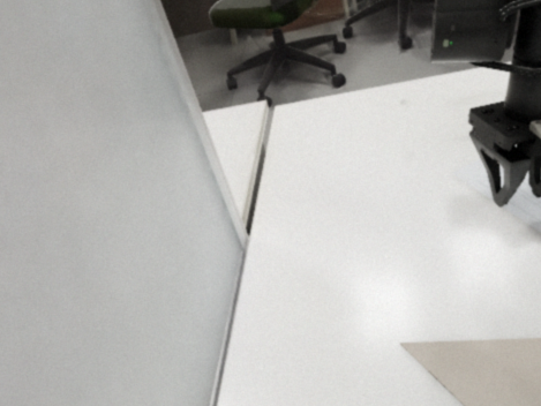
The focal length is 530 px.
What distance separates the surface at (367,140) from the camera? Tell me briefly.
Answer:
The depth is 78.5cm.
camera to the surface at (464,290) distance pls
Tell me briefly.
Answer:
Looks like 53.4cm.
Tell me how far it is between the surface at (37,393) and the surface at (464,290). Tell me briefly.
Answer:
Close to 40.8cm.
distance from camera to the surface at (525,371)? Tell me briefly.
Answer:
The surface at (525,371) sits about 45.1cm away.
What is the Euclidean distance between the surface at (525,371) and the surface at (367,140)? Tell me briefly.
Answer:
41.2cm or so.
